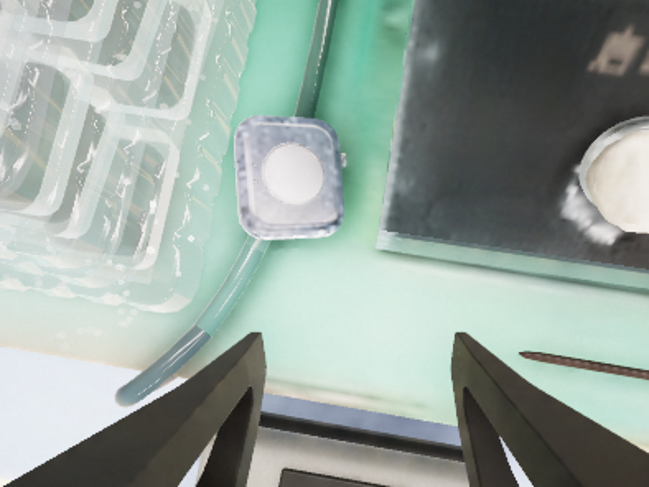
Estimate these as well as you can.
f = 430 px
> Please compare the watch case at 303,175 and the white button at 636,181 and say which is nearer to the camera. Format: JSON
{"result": "white button"}
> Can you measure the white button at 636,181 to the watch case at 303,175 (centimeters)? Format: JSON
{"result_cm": 10.1}
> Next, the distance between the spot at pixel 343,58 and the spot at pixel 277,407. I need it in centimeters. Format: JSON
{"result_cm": 81.0}
